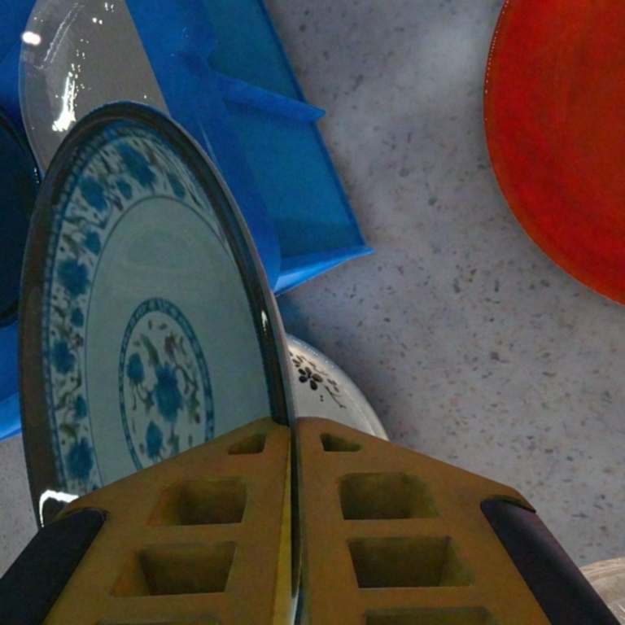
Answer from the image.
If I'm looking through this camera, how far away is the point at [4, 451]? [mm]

about 449 mm

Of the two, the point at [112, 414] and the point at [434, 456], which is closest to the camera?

the point at [112, 414]

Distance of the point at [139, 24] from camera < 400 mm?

yes

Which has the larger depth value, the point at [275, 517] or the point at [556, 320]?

the point at [556, 320]

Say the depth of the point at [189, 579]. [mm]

about 61 mm

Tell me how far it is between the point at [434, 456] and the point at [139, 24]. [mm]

about 200 mm

